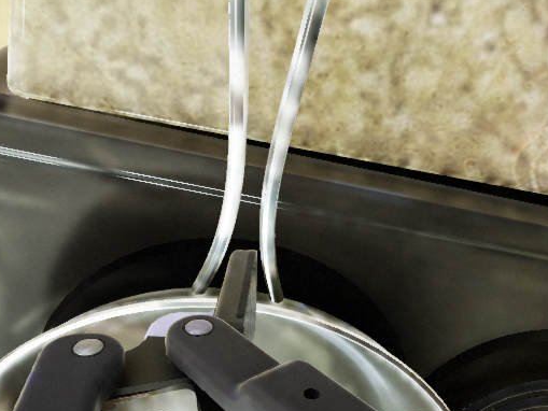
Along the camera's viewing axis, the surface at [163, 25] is 320 mm out.
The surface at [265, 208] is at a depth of 242 mm.
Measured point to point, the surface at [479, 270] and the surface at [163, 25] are 220 mm apart.
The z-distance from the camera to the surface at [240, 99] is 204 mm.
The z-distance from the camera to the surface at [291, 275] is 352 mm.
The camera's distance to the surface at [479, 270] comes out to 359 mm.
